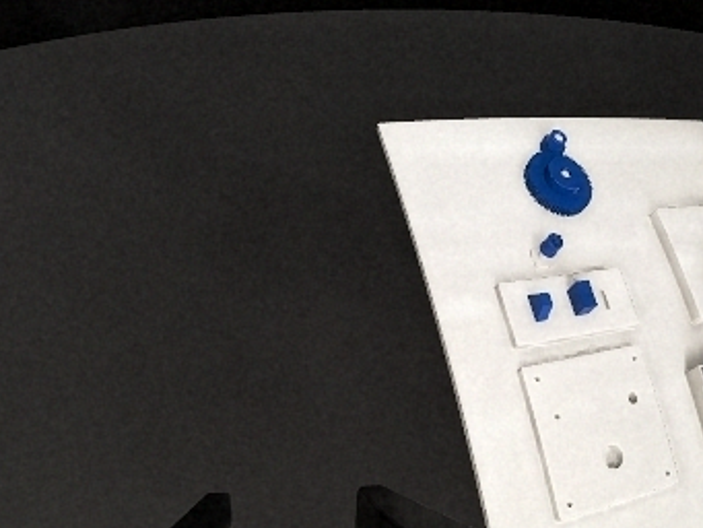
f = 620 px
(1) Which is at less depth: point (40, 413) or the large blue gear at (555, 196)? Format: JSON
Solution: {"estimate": "point (40, 413)"}
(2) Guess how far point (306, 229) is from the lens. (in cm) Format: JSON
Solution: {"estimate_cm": 46.2}
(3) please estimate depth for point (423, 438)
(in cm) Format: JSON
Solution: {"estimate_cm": 40.2}
